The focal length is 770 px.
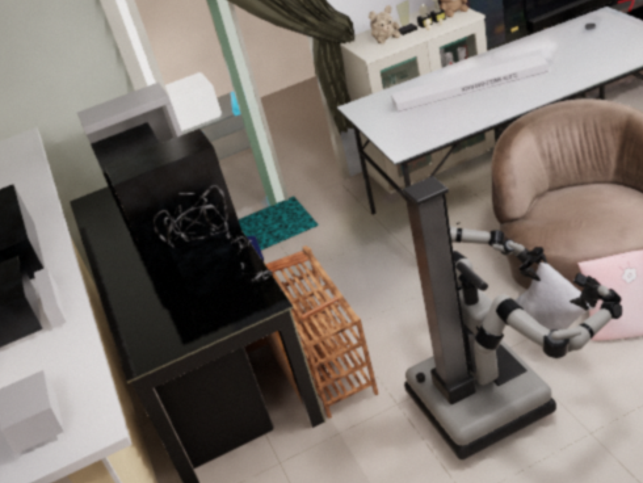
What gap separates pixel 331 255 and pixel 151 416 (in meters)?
1.744

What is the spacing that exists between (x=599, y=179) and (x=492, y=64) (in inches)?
38.15

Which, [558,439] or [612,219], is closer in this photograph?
[558,439]

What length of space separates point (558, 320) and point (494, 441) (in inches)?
23.35

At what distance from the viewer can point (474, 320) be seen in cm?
304.7

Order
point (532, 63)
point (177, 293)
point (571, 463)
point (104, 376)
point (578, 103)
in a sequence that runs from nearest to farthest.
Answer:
1. point (104, 376)
2. point (571, 463)
3. point (177, 293)
4. point (578, 103)
5. point (532, 63)

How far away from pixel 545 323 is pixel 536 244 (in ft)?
1.436

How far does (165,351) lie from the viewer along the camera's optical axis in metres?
3.077

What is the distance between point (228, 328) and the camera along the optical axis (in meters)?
3.104

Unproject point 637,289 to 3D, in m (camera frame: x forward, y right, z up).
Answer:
(3.466, 1.417, -0.215)

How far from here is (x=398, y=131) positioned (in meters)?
4.049

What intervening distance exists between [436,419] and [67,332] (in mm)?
1576

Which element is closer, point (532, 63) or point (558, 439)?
point (558, 439)

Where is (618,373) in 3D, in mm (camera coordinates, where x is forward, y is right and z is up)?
(3444, 1326, -588)

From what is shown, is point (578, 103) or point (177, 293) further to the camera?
point (578, 103)

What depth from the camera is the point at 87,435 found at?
7.533 feet

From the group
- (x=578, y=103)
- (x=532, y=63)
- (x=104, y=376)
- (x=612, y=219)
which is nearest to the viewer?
(x=104, y=376)

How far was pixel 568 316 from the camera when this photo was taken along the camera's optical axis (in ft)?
10.819

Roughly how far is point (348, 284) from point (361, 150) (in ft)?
2.670

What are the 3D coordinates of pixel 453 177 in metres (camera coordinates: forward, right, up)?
(4.965, 0.848, 0.409)

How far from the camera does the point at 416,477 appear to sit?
3234 millimetres

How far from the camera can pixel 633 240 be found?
11.583 feet

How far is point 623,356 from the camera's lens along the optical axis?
351.5cm
